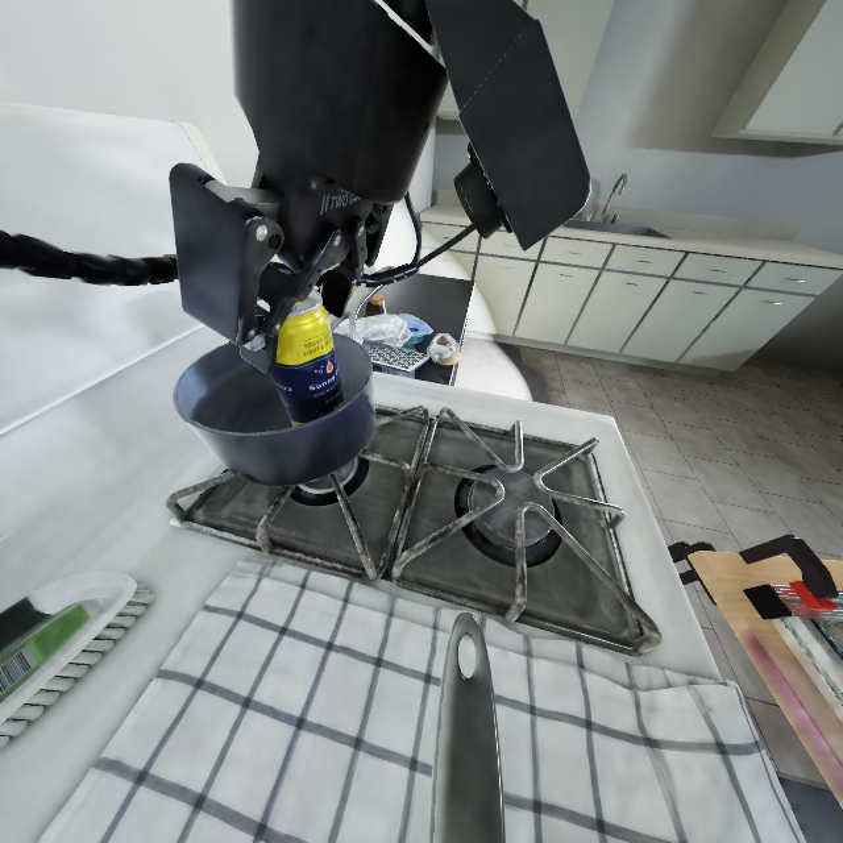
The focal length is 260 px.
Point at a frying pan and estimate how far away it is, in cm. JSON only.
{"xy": [472, 779], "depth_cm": 8.9}
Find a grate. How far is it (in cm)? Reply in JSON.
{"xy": [586, 447], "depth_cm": 30.7}
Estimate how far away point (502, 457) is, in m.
0.35
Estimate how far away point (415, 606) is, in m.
0.21
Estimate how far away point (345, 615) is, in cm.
20.6
